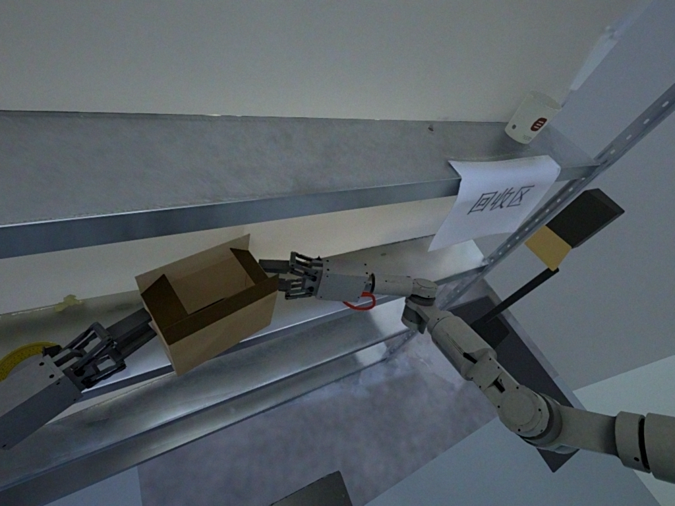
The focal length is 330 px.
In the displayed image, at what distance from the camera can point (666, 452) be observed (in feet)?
1.212

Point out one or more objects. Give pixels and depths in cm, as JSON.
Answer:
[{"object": "white paper cup", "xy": [526, 122], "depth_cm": 65.6}, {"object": "brown cardboard box", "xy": [223, 277], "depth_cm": 63.8}]

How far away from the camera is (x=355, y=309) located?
79.1cm

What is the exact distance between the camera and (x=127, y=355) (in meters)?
0.527

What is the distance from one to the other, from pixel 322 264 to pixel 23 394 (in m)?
0.457

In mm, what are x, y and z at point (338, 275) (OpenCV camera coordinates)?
(2, 43, 641)

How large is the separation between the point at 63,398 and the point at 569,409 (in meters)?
0.712

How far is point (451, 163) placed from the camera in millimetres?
536

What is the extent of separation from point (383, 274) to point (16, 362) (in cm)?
65.1

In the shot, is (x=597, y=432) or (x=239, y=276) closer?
(x=597, y=432)

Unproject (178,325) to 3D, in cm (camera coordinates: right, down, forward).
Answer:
(-22.5, 10.2, 46.6)

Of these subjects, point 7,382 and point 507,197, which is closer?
point 7,382

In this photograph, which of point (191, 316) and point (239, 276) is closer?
point (191, 316)

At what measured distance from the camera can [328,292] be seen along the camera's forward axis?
26.75 inches

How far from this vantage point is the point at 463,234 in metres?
0.647

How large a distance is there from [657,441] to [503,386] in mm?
171

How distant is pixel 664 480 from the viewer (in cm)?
37.9

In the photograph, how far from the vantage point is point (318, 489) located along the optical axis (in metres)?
0.925
